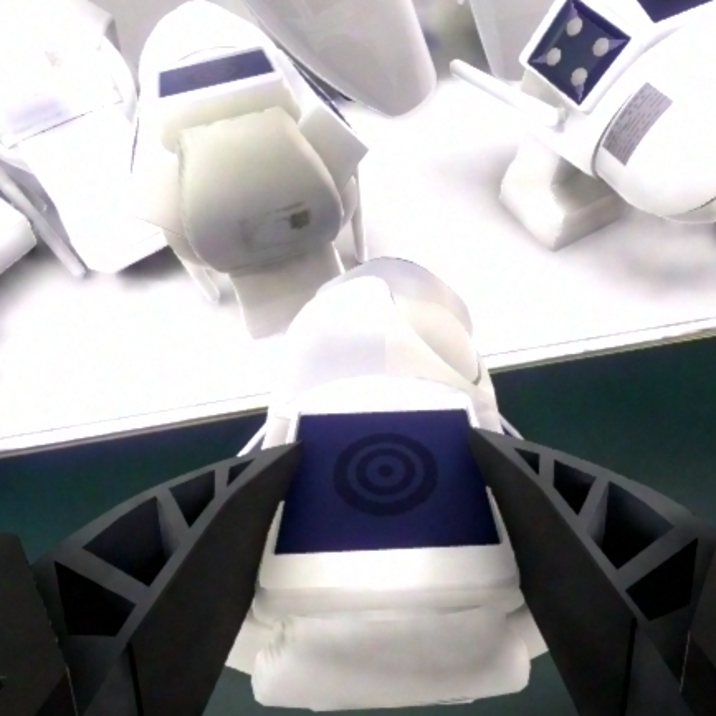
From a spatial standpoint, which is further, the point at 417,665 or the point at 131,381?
the point at 131,381

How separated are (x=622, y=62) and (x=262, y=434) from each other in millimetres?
244

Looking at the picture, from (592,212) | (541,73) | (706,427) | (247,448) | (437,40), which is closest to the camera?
(247,448)

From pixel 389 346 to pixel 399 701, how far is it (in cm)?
9.5

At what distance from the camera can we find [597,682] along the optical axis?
6.1cm

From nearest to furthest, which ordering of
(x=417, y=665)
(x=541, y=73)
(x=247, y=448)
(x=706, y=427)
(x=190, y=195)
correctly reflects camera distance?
(x=417, y=665)
(x=247, y=448)
(x=190, y=195)
(x=541, y=73)
(x=706, y=427)

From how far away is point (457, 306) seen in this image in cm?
18.9

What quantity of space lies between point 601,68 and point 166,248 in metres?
0.319

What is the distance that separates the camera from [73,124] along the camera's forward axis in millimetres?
286

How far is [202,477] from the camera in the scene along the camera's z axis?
0.097 metres

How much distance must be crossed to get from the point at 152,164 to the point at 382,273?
107mm

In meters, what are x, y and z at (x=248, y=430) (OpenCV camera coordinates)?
(-0.073, 0.049, 0.326)

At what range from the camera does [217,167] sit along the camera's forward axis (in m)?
0.196

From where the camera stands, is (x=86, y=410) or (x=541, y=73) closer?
(x=541, y=73)

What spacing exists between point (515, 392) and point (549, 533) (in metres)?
0.258

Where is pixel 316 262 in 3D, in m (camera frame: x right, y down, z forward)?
(-0.023, -0.058, 0.272)

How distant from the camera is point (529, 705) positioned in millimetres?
246

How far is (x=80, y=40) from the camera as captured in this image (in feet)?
0.910

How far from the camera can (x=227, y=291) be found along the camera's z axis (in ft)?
1.141

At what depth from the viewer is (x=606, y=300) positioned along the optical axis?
12.50 inches

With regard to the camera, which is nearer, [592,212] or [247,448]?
[247,448]

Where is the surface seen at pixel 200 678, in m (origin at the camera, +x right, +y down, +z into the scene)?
(-0.023, 0.047, 0.073)

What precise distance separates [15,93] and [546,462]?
1.116 ft
